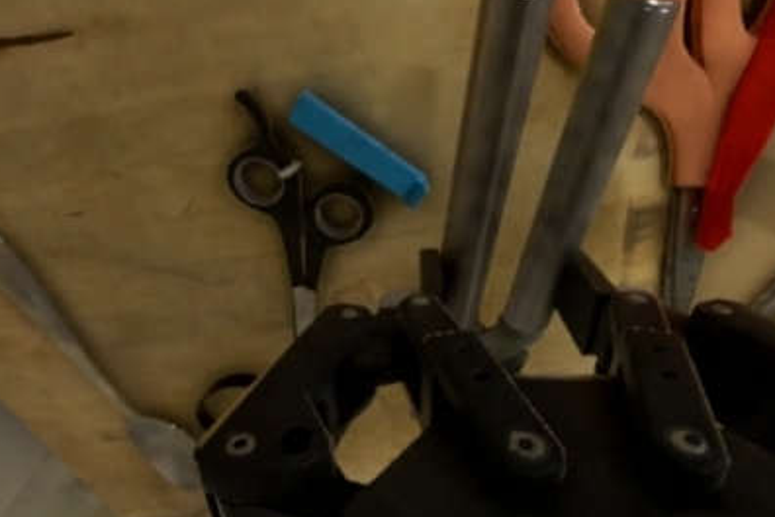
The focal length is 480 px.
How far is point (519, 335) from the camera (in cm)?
18.1
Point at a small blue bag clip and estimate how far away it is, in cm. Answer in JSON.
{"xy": [372, 151], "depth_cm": 18.2}
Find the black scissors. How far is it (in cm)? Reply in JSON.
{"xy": [300, 263], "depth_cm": 21.8}
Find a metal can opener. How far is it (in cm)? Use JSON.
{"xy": [547, 259], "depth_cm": 14.8}
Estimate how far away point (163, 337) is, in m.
0.26
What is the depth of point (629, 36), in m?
0.11
